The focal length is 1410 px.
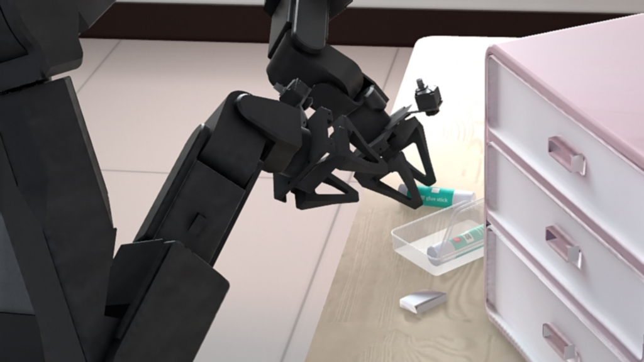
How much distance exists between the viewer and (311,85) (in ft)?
5.703

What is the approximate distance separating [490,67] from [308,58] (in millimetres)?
358

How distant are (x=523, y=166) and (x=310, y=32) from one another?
446mm

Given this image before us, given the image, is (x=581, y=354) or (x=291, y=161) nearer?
(x=581, y=354)

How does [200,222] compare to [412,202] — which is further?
[412,202]

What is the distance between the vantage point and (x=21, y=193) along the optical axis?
4.246 ft

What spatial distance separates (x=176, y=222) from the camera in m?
1.410

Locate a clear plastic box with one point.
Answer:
(433, 230)

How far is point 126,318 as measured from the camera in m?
1.322

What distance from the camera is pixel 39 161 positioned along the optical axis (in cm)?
129.2

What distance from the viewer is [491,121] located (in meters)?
1.447

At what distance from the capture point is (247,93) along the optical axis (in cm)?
152.8

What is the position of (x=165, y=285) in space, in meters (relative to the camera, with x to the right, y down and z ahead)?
(-0.149, 0.099, 1.343)

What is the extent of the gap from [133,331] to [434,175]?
0.607m

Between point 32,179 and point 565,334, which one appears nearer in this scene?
point 32,179

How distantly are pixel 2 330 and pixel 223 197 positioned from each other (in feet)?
1.278

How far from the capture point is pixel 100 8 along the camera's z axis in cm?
144.4

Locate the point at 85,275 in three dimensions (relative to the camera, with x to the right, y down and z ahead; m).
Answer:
(-0.219, 0.088, 1.309)
